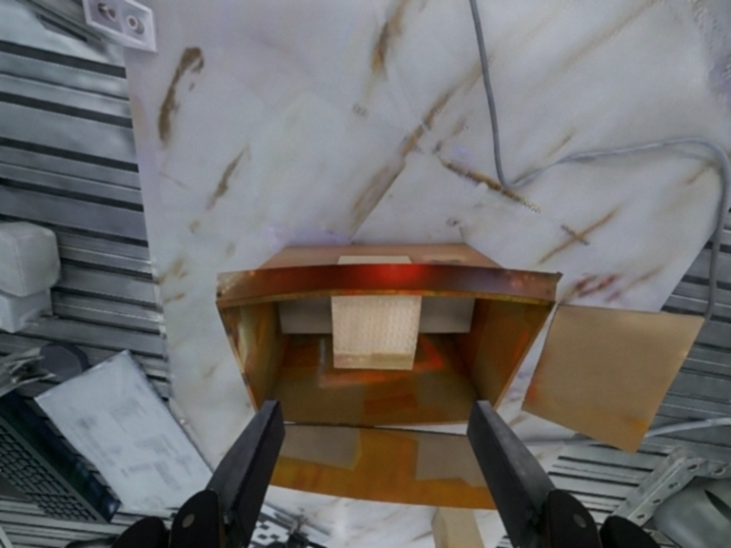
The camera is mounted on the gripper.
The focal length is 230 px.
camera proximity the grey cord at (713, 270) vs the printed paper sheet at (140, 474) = The grey cord
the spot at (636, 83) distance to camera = 209 mm
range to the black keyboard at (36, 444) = 353 mm
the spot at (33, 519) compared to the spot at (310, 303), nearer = The spot at (310, 303)
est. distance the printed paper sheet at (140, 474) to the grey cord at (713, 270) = 851 mm
